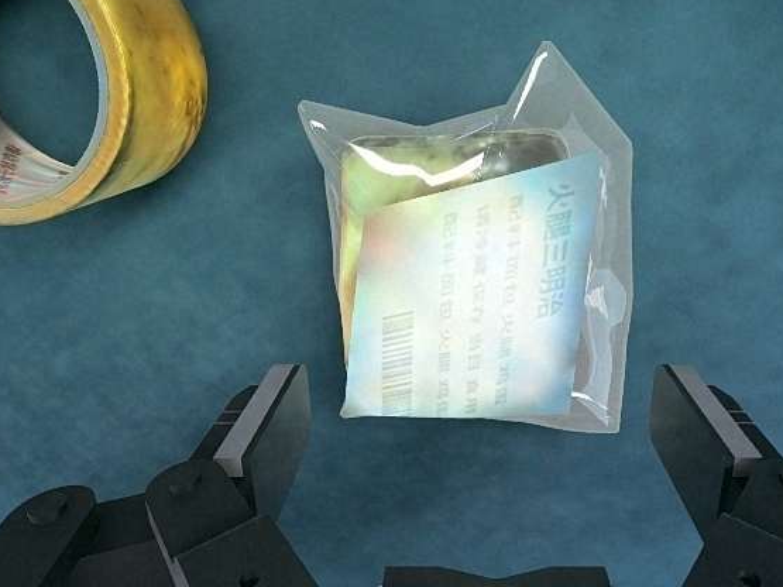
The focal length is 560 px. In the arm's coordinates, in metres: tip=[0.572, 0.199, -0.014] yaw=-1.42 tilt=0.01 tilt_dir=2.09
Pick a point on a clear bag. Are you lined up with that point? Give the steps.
Clear bag: at (494, 261)
Where the gripper would land: (477, 318)
Gap right in the image ≈ 0.005 m
Gap up in the image ≈ 0.019 m
Image right, in the arm's axes = (cos(yaw), sin(yaw)) = (cos(-1.42), sin(-1.42)) = (0.150, -0.989)
Image up, in the arm's axes = (-sin(yaw), cos(yaw)) = (0.989, 0.150)
Move = gap right × image right + gap up × image up = 0.005 × (0.150, -0.989) + 0.019 × (0.989, 0.150) = (0.020, -0.002) m
Target = tip + move = (0.572, 0.199) + (0.020, -0.002) = (0.592, 0.197) m
Distance to move = √(0.020² + (-0.002)²) = 0.02010 m
Lined up (within 0.02 m)? 0.02010 ≥ 0.02, so no
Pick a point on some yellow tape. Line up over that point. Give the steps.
Yellow tape: at (126, 41)
Where the gripper would land: (477, 318)
Gap right in the image ≈ -0.100 m
Gap up in the image ≈ 0.085 m
Image right, in the arm's axes = (cos(yaw), sin(yaw)) = (cos(-1.42), sin(-1.42)) = (0.150, -0.989)
Image up, in the arm's axes = (-sin(yaw), cos(yaw)) = (0.989, 0.150)
Move = gap right × image right + gap up × image up = -0.100 × (0.150, -0.989) + 0.085 × (0.989, 0.150) = (0.069, 0.112) m
Target = tip + move = (0.572, 0.199) + (0.069, 0.112) = (0.641, 0.311) m
Distance to move = √(0.069² + 0.112²) = 0.132 m
Lined up to begin with (within 0.02 m)? 0.132 ≥ 0.02, so no
